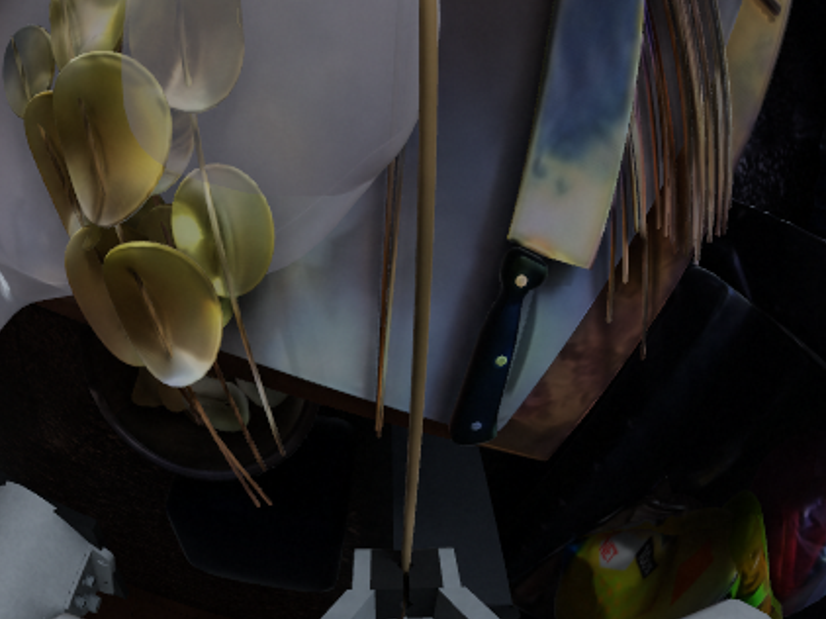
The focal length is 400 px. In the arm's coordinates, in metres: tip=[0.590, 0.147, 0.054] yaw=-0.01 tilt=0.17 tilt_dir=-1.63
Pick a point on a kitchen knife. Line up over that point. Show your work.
Kitchen knife: pixel (601, 100)
Where the gripper would land: (397, 377)
Gap right in the image ~ 0.083 m
Gap up in the image ~ 0.139 m
Image right, in the arm's axes = (cos(yaw), sin(yaw)) = (cos(-0.01), sin(-0.01)) = (1.000, -0.010)
Image up, in the arm's axes = (-sin(yaw), cos(yaw)) = (0.010, 1.000)
Move = gap right * image right + gap up * image up = 0.083 * (1.000, -0.010) + 0.139 * (0.010, 1.000) = (0.084, 0.138) m
Target = tip + move = (0.590, 0.147) + (0.084, 0.138) = (0.674, 0.285) m
Length of the move = sqrt(0.084**2 + 0.138**2) = 0.162 m
Lined up before moving (within 0.02 m)? 0.162 >= 0.02, so no
